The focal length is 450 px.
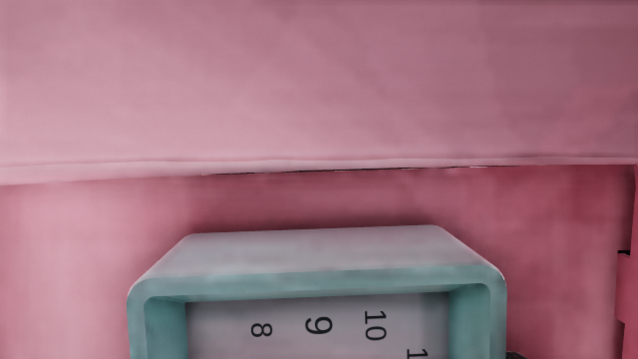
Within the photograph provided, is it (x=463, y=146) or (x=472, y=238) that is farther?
(x=472, y=238)

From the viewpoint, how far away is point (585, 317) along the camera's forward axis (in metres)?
0.105

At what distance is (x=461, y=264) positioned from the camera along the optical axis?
71mm

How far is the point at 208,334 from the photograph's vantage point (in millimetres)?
79

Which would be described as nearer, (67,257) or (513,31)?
(513,31)

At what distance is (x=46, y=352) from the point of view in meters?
0.101

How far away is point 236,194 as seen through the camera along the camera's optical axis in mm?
99

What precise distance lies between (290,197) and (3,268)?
64 millimetres

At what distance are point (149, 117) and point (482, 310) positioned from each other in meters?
0.058

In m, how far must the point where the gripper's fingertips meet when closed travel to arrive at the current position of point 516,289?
0.048

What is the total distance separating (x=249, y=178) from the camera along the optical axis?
0.099m

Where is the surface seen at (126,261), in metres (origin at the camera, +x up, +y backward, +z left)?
(-0.018, -0.100, 0.042)

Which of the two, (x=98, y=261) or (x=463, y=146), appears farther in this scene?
(x=98, y=261)

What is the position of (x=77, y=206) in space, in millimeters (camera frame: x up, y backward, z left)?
(-6, -98, 52)

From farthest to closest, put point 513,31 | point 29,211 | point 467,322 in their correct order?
point 29,211, point 467,322, point 513,31

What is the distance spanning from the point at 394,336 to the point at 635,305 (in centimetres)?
5.8

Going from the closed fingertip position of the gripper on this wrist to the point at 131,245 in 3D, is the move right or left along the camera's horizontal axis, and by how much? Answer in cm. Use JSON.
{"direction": "left", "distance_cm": 4.2}

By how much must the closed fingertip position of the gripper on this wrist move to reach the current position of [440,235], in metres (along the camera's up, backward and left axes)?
(0.032, 0.008, -0.023)

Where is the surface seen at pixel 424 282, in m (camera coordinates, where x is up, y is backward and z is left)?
(-0.016, -0.071, -0.016)

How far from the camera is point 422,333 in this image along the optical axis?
0.080m

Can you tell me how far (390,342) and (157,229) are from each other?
0.055 meters

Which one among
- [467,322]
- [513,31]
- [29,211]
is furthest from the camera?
[29,211]

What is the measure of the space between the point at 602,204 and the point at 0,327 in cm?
13.6

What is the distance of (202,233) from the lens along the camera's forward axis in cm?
9.6

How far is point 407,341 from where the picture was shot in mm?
80

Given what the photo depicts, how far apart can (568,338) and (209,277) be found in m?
0.086
